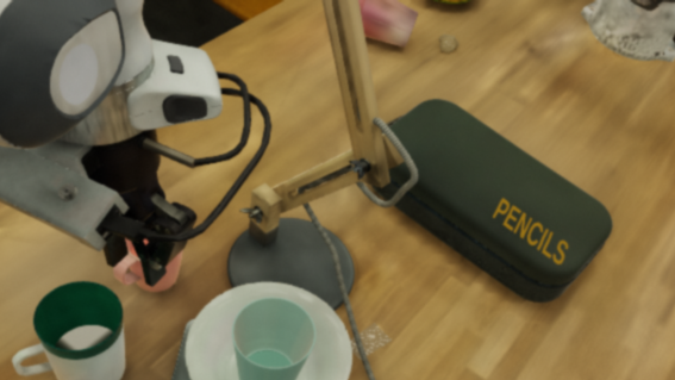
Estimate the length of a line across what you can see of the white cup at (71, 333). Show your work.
Physical size ≈ 8.9 cm
Edge pixels: (33, 319), (124, 353)
Apparent size = √((124 - 33)² + (353 - 319)²) = 97 px
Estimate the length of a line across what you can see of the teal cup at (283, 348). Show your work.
Physical size ≈ 7.2 cm
Edge pixels: (234, 348), (312, 348)
Apparent size = 312 - 234 = 78 px
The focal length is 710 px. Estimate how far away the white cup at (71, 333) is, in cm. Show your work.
Depth = focal length × physical size / apparent size = 710 × 8.9 / 97 = 65.1 cm
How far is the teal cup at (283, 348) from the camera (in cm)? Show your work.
Depth = focal length × physical size / apparent size = 710 × 7.2 / 78 = 65.5 cm
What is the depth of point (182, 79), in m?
0.503
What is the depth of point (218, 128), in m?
0.952
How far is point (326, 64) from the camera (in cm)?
107.9
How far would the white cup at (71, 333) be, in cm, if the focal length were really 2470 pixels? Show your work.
Depth = focal length × physical size / apparent size = 2470 × 8.9 / 97 = 226.6 cm
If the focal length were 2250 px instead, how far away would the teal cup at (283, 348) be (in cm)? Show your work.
Depth = focal length × physical size / apparent size = 2250 × 7.2 / 78 = 207.7 cm
